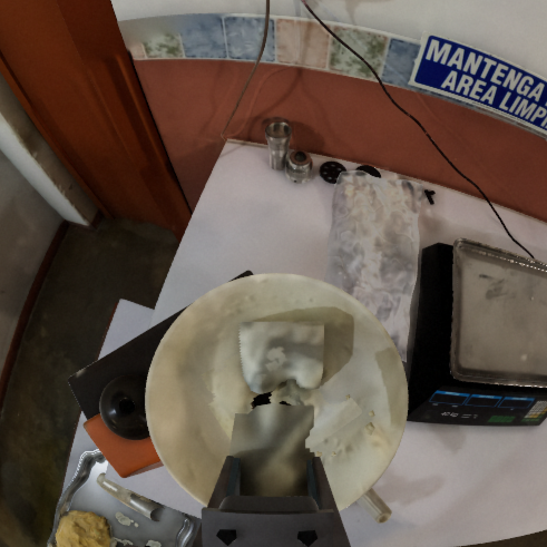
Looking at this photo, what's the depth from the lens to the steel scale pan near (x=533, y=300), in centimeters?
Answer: About 45 cm
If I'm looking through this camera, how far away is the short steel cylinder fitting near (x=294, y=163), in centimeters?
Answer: About 63 cm
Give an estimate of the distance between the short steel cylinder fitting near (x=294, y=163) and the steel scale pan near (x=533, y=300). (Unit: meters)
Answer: About 0.55 m
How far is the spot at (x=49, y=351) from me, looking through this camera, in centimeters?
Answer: About 141 cm
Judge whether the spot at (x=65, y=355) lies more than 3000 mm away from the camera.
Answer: No
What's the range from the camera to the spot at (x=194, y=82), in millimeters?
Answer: About 596 mm
